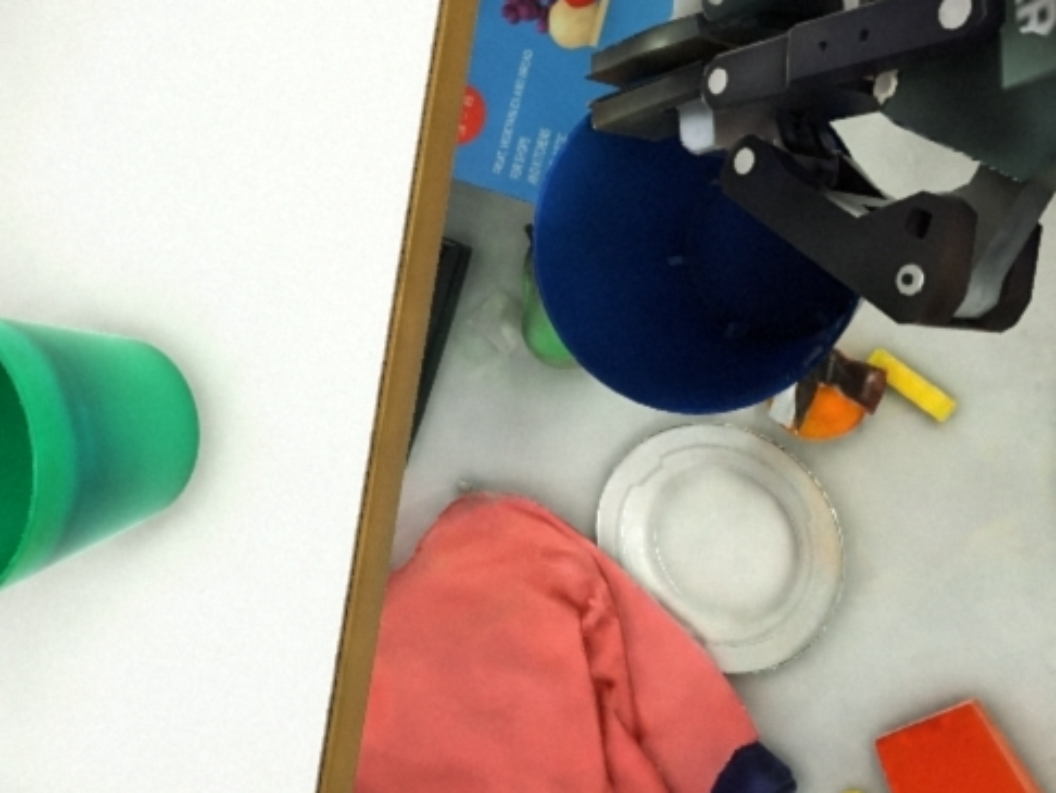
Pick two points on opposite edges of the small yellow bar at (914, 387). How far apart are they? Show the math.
Real size ≈ 5.2 cm
Opposite edges: (871, 355), (949, 412)
Apparent size = sqrt((949 - 871)^2 + (412 - 355)^2) = 97 px
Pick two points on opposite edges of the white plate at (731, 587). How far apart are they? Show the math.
Real size ≈ 15.3 cm
Opposite edges: (636, 443), (823, 629)
Apparent size = sqrt((823 - 636)^2 + (629 - 443)^2) = 264 px
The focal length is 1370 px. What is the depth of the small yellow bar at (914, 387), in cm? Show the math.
Distance from the camera = focal length * real size / apparent size = 1370 * 5.2 / 97 = 73.4 cm
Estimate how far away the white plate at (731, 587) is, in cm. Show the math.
Distance from the camera = focal length * real size / apparent size = 1370 * 15.3 / 264 = 79.4 cm
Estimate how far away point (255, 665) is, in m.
0.395
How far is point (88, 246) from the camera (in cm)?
42.1
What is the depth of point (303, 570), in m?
0.385
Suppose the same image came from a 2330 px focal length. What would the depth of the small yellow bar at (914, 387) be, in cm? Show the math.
Distance from the camera = focal length * real size / apparent size = 2330 * 5.2 / 97 = 124.9 cm
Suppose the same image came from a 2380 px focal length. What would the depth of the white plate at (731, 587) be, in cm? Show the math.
Distance from the camera = focal length * real size / apparent size = 2380 * 15.3 / 264 = 137.9 cm
